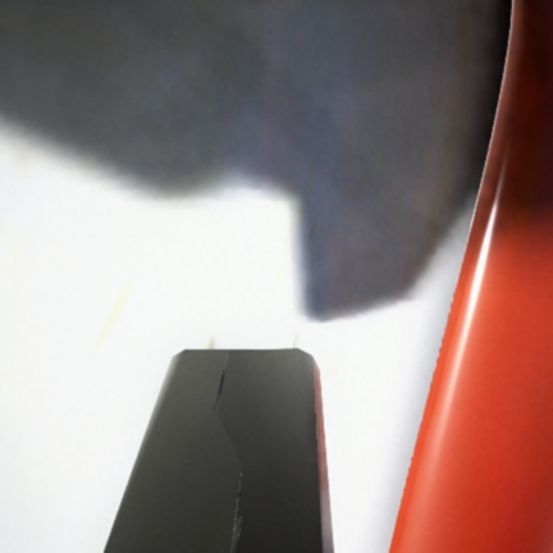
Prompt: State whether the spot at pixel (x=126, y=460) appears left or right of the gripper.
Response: left

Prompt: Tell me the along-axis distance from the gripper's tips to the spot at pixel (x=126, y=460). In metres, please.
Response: 0.027 m

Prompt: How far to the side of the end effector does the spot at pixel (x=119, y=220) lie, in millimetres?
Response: 13 mm to the left

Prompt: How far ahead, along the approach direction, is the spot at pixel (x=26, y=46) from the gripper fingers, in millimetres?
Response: 21 mm

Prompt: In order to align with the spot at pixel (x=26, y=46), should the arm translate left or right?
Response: left

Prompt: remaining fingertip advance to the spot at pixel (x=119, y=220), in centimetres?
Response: 2.4 cm

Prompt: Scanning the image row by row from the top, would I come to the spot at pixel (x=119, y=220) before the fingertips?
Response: yes

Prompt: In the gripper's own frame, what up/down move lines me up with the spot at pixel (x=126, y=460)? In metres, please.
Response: 0.011 m down

